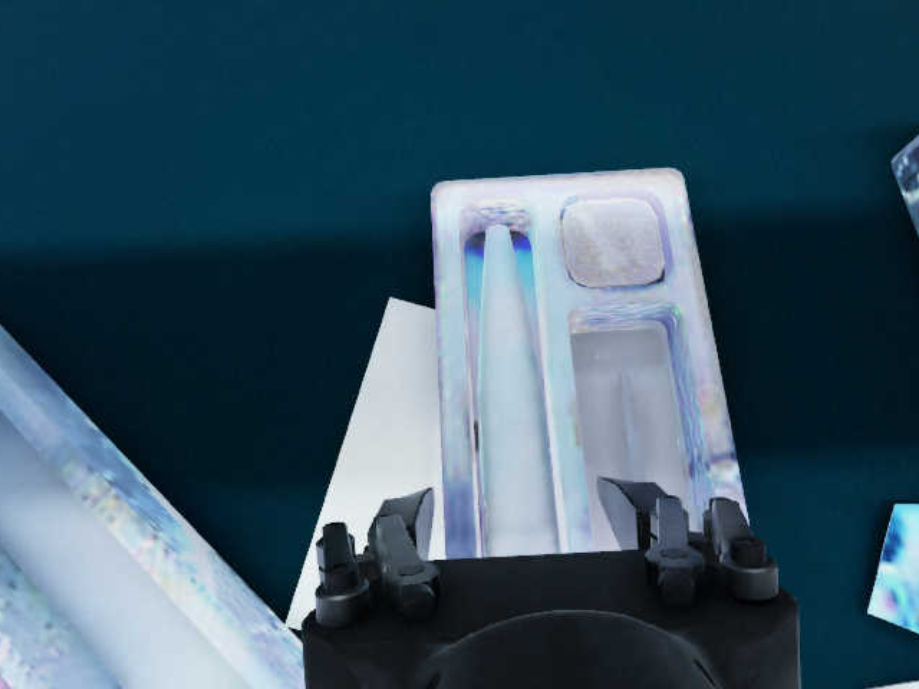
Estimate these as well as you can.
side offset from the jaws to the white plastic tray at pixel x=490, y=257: 0.9 cm to the left.
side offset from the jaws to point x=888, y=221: 18.0 cm to the right.
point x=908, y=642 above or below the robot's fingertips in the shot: Below.
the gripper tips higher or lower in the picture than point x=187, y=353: Lower.
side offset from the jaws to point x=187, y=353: 14.5 cm to the left.
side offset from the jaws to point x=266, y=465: 10.4 cm to the left.
